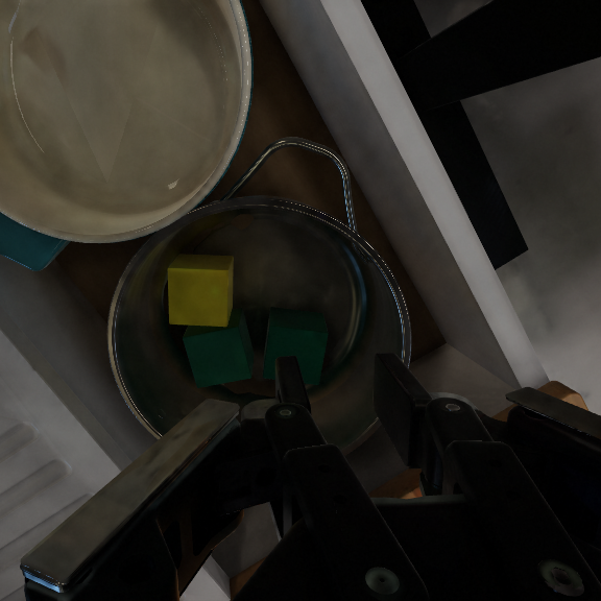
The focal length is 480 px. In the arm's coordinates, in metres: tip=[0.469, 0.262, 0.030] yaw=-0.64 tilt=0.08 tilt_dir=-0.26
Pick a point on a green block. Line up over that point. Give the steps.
Green block: pixel (216, 354)
Going straight down, the gripper lands at: (288, 304)
Error right in the picture ≈ -0.040 m
Error up in the picture ≈ -0.018 m
Picture right, in the arm's axes = (cos(yaw), sin(yaw)) = (cos(-0.64), sin(-0.64)) = (0.802, -0.597)
Picture up, in the arm's axes = (-sin(yaw), cos(yaw)) = (0.597, 0.802)
Move = error right * picture right + error up * picture up = -0.040 * (0.802, -0.597) + (-0.018) * (0.597, 0.802) = (-0.043, 0.009) m
Target = tip + move = (0.469, 0.262) + (-0.043, 0.009) = (0.426, 0.271) m
Length of the move = sqrt((-0.043)^2 + 0.009^2) = 0.044 m
Lined up already (within 0.02 m)? 0.044 >= 0.02, so no
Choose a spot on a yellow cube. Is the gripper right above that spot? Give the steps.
Yellow cube: pixel (187, 299)
Going straight down, the gripper lands at: (288, 304)
Error right in the picture ≈ -0.053 m
Error up in the picture ≈ 0.011 m
Picture right, in the arm's axes = (cos(yaw), sin(yaw)) = (cos(-0.64), sin(-0.64)) = (0.802, -0.597)
Picture up, in the arm's axes = (-sin(yaw), cos(yaw)) = (0.597, 0.802)
Move = error right * picture right + error up * picture up = -0.053 * (0.802, -0.597) + 0.011 * (0.597, 0.802) = (-0.036, 0.040) m
Target = tip + move = (0.469, 0.262) + (-0.036, 0.040) = (0.433, 0.302) m
Length of the move = sqrt((-0.036)^2 + 0.040^2) = 0.054 m
Lined up (within 0.02 m)? 0.054 >= 0.02, so no
